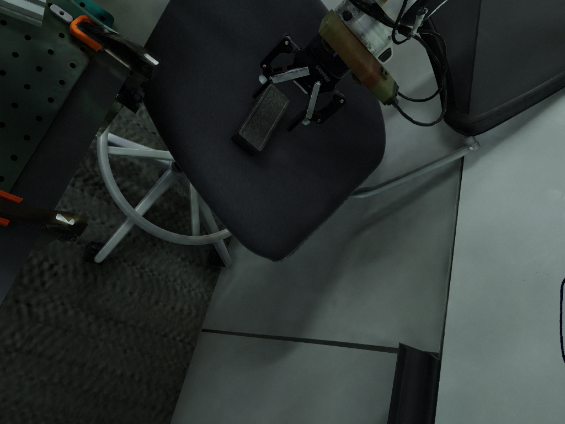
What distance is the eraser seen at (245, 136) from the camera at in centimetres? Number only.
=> 69.3
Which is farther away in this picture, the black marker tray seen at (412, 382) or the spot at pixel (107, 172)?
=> spot at pixel (107, 172)
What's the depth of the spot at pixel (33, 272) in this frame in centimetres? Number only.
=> 116.6
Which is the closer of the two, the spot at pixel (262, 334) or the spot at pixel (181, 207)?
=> spot at pixel (262, 334)
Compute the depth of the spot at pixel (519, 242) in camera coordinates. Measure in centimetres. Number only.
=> 66.1
